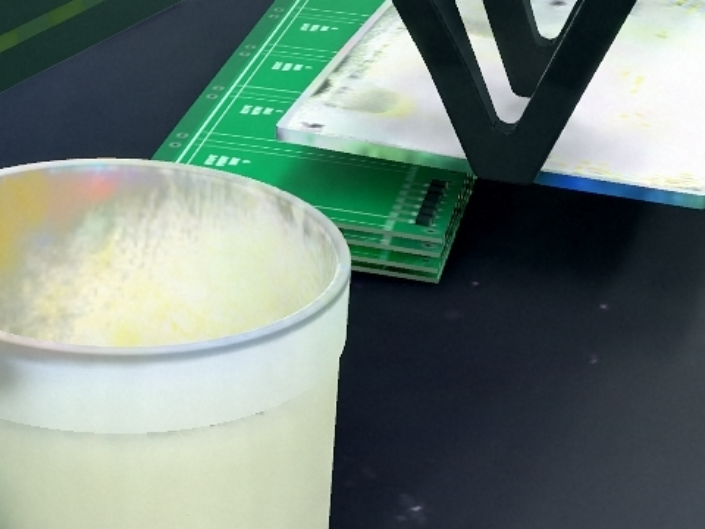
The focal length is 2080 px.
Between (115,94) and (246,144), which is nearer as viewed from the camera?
(246,144)

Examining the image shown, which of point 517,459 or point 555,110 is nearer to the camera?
point 517,459

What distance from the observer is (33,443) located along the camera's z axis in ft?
1.130

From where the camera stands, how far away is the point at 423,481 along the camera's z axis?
42.6 centimetres

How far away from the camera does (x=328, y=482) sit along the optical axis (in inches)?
15.12

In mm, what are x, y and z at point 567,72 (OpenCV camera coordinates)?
(48, -43, 465)

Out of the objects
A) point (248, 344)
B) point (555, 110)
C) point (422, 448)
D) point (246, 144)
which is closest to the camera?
point (248, 344)

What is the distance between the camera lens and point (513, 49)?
1.721ft

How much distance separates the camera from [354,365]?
0.471 metres

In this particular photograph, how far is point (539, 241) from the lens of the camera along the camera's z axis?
1.773ft

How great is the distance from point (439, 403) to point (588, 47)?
3.34 inches

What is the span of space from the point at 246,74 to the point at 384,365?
0.513ft

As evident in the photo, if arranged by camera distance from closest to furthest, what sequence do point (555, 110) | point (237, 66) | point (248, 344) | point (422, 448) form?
1. point (248, 344)
2. point (422, 448)
3. point (555, 110)
4. point (237, 66)

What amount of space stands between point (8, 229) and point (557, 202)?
202 mm

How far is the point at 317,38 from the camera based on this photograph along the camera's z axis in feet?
2.083

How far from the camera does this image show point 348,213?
51.5cm

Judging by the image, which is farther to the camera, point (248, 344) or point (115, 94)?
point (115, 94)

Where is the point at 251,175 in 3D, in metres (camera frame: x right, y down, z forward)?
(-0.026, -0.023, 0.532)

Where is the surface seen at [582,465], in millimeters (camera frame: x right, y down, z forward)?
(48, 42, 436)

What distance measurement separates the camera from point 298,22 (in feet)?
2.127

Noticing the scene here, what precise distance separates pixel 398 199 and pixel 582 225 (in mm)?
57

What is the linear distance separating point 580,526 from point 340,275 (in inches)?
3.30

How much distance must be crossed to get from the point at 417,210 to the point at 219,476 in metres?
0.179
